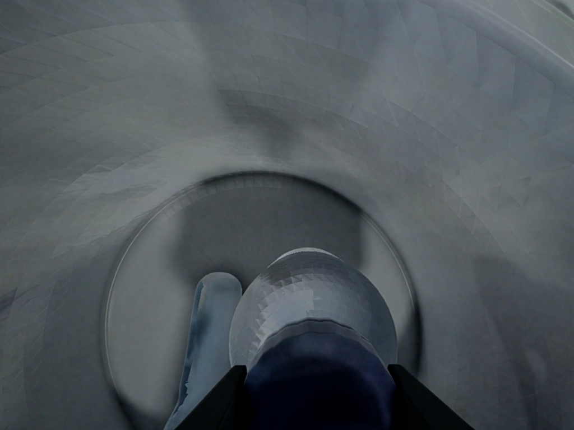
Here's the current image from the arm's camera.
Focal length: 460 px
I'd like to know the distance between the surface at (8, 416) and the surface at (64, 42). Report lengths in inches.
~7.7 in
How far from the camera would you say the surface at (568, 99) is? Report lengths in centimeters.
Close to 7.9 cm.
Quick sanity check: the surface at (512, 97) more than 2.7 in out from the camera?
yes
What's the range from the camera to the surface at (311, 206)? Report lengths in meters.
That's 0.312 m.
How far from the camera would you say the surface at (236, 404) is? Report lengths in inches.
Roughly 3.6 in from the viewpoint.
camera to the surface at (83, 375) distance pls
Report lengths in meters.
About 0.290 m.
